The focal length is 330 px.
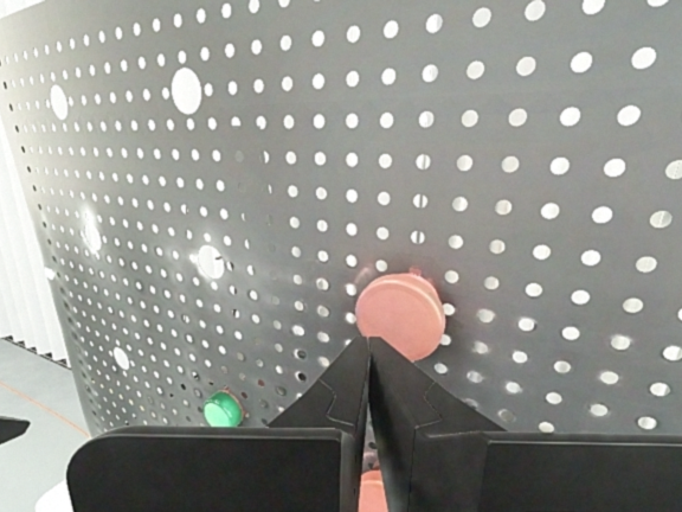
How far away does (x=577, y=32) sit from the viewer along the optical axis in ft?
0.333

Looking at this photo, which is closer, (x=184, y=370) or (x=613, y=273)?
(x=613, y=273)

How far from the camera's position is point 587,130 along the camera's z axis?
0.352 ft

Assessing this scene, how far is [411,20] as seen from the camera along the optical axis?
12.0 centimetres

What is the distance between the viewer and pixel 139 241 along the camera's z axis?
0.235m

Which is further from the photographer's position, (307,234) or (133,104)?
(133,104)

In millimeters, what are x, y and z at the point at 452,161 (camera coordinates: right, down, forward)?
(44, -37, 128)

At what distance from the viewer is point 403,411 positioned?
6.2cm

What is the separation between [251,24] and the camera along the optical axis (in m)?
0.148

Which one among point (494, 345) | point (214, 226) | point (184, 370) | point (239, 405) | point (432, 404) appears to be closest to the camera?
point (432, 404)

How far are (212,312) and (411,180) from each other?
15.8cm

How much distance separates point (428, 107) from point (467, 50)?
0.072ft

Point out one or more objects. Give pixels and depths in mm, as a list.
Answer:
- green push button (229, 415): 226 mm

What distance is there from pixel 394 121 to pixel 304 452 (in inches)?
4.98

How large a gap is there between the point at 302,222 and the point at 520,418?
138 mm

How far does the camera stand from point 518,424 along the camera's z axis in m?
0.149

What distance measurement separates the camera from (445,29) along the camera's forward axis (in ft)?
0.382

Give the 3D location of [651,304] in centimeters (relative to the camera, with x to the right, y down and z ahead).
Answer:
(11.1, 1.7, 11.4)
